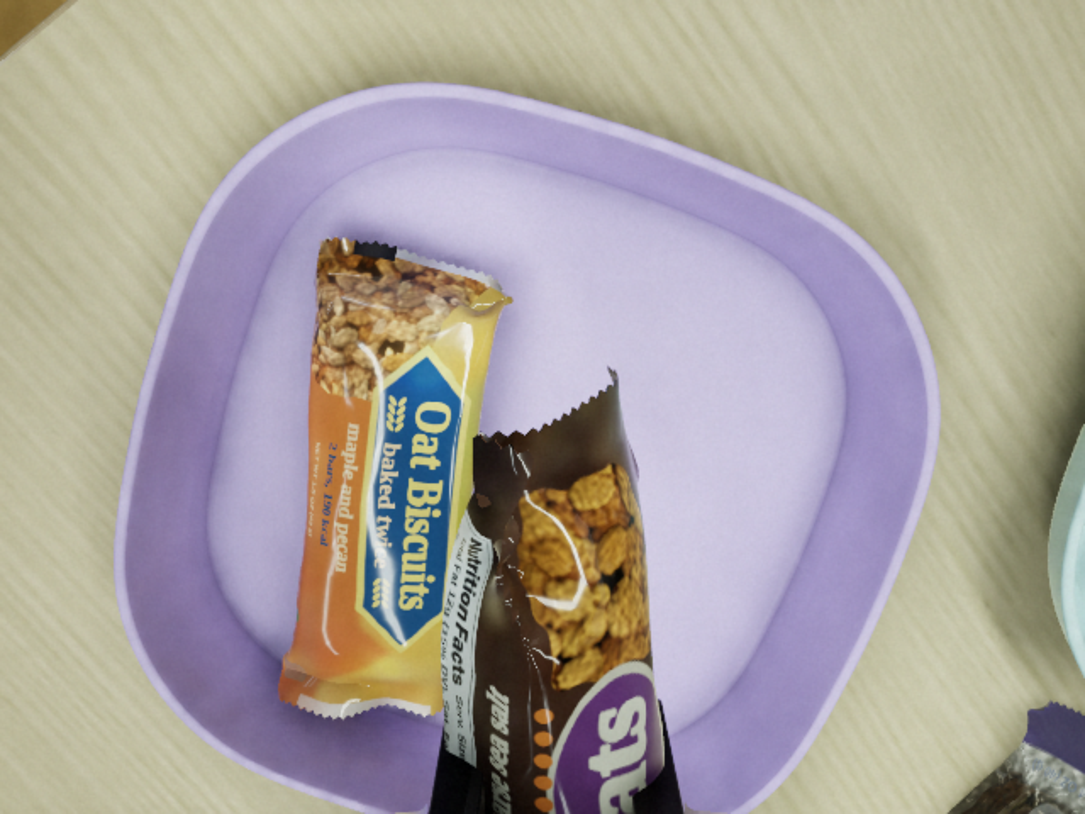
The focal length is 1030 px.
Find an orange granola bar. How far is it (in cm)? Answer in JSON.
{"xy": [397, 504], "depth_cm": 24.6}
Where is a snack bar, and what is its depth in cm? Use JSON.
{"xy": [538, 696], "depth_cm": 14.0}
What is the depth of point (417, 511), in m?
0.25
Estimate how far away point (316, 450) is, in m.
0.25
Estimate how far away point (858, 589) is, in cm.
25.7
